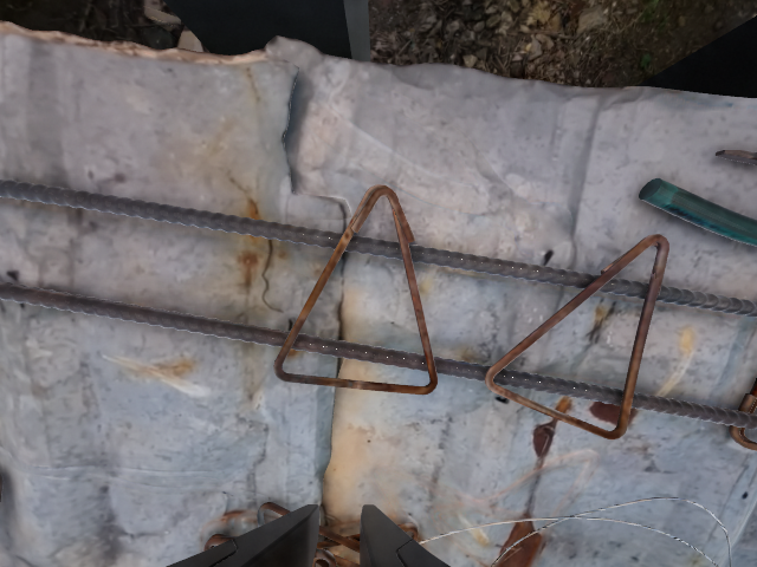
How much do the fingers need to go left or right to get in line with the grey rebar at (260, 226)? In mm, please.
Left by 61 millimeters.
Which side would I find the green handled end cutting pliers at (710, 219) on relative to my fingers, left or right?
Right.
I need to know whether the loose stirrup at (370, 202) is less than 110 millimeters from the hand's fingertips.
No.
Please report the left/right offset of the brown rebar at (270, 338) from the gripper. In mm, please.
Left by 59 millimeters.
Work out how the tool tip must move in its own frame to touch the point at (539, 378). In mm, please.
Right by 124 millimeters / up by 25 millimeters / forward by 98 millimeters.
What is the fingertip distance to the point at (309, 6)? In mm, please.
309 millimeters.
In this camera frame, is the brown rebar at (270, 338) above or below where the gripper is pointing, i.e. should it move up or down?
Up.
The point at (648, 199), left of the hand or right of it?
Right.
